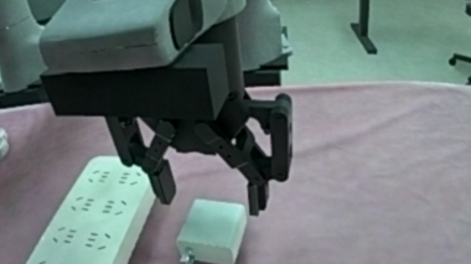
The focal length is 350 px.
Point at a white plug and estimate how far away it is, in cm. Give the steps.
Pixel: (198, 234)
Edges: (182, 228), (240, 245)
Span in pixels = sqrt((240 - 182)**2 + (245 - 228)**2) = 60 px
Real span ~ 5.3 cm
Depth = focal length * real span / span in pixels = 350 * 5.3 / 60 = 30.9 cm
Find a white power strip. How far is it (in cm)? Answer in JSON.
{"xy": [93, 243], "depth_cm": 30.5}
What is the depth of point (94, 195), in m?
0.354
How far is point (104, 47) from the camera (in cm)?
12.8
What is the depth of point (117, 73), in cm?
14.8
